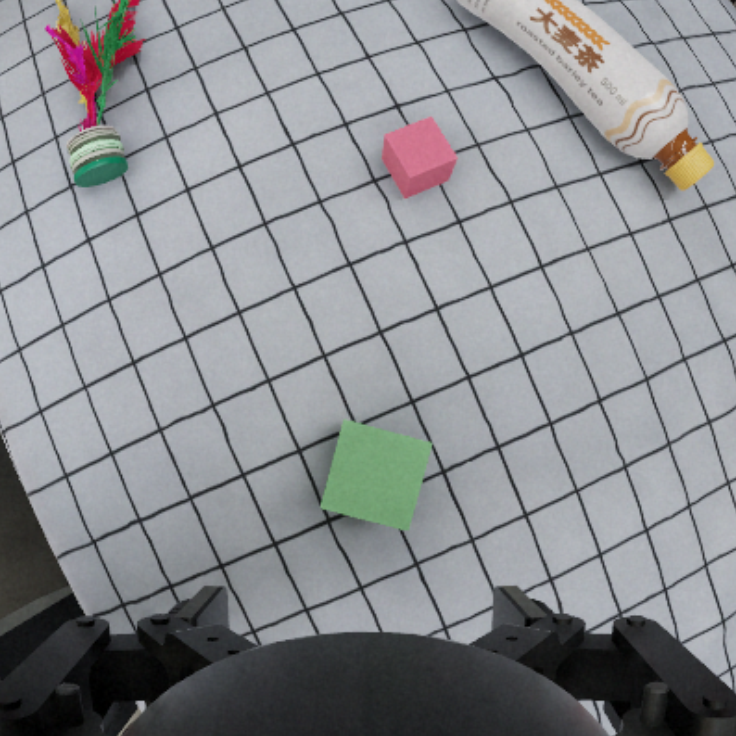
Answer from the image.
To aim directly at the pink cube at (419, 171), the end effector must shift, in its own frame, up.
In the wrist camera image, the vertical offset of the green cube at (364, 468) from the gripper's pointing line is 0.04 m up.
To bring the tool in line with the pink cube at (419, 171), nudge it right.
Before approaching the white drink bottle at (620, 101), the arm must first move 0.17 m right and 0.27 m up.
